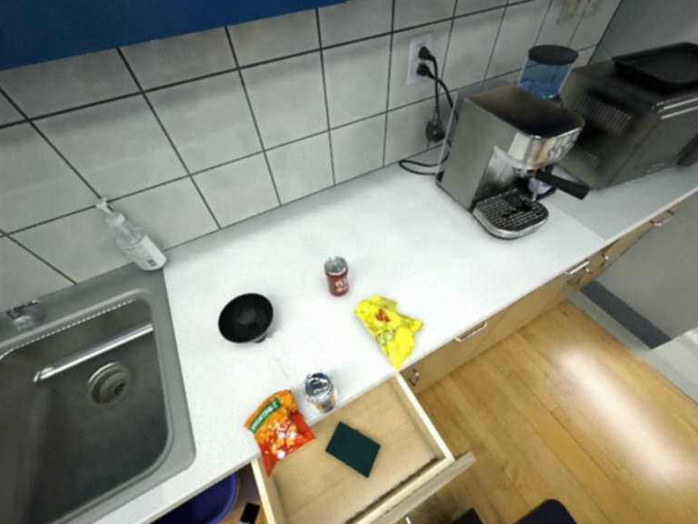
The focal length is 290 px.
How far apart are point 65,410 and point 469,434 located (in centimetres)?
141.5

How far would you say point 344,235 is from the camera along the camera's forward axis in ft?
2.893

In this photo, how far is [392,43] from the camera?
775 mm

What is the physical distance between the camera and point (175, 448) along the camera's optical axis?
1.840 ft

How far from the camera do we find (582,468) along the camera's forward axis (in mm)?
1200

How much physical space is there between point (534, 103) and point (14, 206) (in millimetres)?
1196

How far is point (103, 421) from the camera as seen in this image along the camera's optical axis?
717 millimetres

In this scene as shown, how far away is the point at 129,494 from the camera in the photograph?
1.710 ft

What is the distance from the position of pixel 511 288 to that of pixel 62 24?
0.870m

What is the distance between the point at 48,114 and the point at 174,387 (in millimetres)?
590

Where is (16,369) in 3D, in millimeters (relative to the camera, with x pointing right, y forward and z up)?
(-829, 731, -268)

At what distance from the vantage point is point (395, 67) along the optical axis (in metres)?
0.826

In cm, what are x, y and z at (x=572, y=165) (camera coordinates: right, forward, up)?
(74.7, 97.8, 32.4)

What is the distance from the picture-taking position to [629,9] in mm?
1065

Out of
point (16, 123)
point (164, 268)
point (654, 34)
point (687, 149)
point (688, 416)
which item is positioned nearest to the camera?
point (16, 123)

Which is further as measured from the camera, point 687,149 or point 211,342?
point 687,149

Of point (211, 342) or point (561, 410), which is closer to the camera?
point (211, 342)
